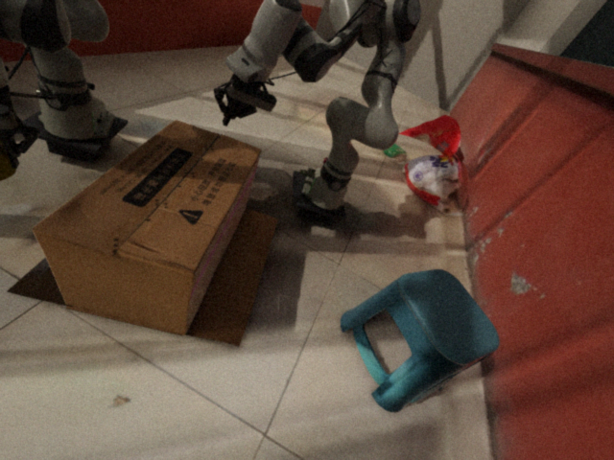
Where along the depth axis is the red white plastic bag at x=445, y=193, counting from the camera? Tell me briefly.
The red white plastic bag at x=445, y=193 sits about 1631 millimetres away.
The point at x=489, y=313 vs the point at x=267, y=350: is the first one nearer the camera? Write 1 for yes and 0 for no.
0
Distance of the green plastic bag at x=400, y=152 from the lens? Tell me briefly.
Maybe 1992 millimetres.
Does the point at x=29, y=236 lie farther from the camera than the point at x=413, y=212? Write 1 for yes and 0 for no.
0
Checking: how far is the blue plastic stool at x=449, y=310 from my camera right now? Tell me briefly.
717 millimetres, roughly.
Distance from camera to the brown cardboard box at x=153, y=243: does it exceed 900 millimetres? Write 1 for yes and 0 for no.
0
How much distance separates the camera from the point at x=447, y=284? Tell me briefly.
It's 791 millimetres away.
